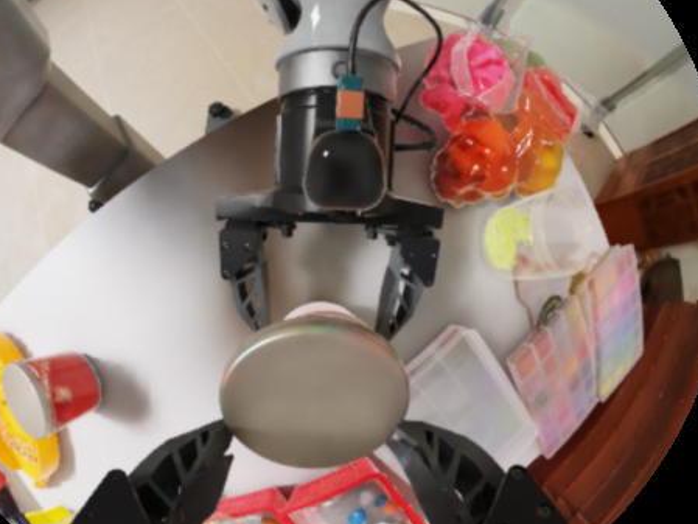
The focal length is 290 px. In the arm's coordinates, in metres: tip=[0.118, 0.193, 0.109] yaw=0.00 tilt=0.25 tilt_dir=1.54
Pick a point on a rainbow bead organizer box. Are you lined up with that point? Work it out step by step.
Rainbow bead organizer box: pixel (538, 377)
Where the gripper would land: (312, 371)
Offset right in the image ≈ 0.261 m
Offset up in the image ≈ -0.053 m
Image right, in the arm's axes = (cos(yaw), sin(yaw)) = (cos(0.00), sin(0.00)) = (1.000, 0.000)
Image up, in the arm's axes = (-sin(yaw), cos(yaw)) = (0.000, 1.000)
Move = offset right * image right + offset up * image up = 0.261 * (1.000, 0.000) + (-0.053) * (0.000, 1.000) = (0.261, -0.053) m
Target = tip + move = (0.118, 0.193) + (0.261, -0.053) = (0.379, 0.140) m
Distance to move = sqrt(0.261^2 + (-0.053)^2) = 0.266 m
Lined up (within 0.02 m)? 0.266 >= 0.02, so no
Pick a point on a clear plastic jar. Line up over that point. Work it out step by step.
Clear plastic jar: pixel (543, 246)
Where the gripper would land: (312, 371)
Offset right in the image ≈ 0.188 m
Offset up in the image ≈ 0.092 m
Image right, in the arm's axes = (cos(yaw), sin(yaw)) = (cos(0.00), sin(0.00)) = (1.000, 0.000)
Image up, in the arm's axes = (-sin(yaw), cos(yaw)) = (0.000, 1.000)
Move = offset right * image right + offset up * image up = 0.188 * (1.000, 0.000) + 0.092 * (0.000, 1.000) = (0.188, 0.092) m
Target = tip + move = (0.118, 0.193) + (0.188, 0.092) = (0.306, 0.285) m
Distance to move = sqrt(0.188^2 + 0.092^2) = 0.209 m
Lined up already (within 0.02 m)? 0.209 >= 0.02, so no
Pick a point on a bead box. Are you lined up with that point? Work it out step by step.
Bead box: pixel (621, 280)
Where the gripper would land: (312, 371)
Offset right in the image ≈ 0.425 m
Offset up in the image ≈ 0.045 m
Image right, in the arm's axes = (cos(yaw), sin(yaw)) = (cos(0.00), sin(0.00)) = (1.000, 0.000)
Image up, in the arm's axes = (-sin(yaw), cos(yaw)) = (0.000, 1.000)
Move = offset right * image right + offset up * image up = 0.425 * (1.000, 0.000) + 0.045 * (0.000, 1.000) = (0.425, 0.045) m
Target = tip + move = (0.118, 0.193) + (0.425, 0.045) = (0.543, 0.238) m
Distance to move = sqrt(0.425^2 + 0.045^2) = 0.427 m
Lined up (within 0.02 m)? 0.427 >= 0.02, so no
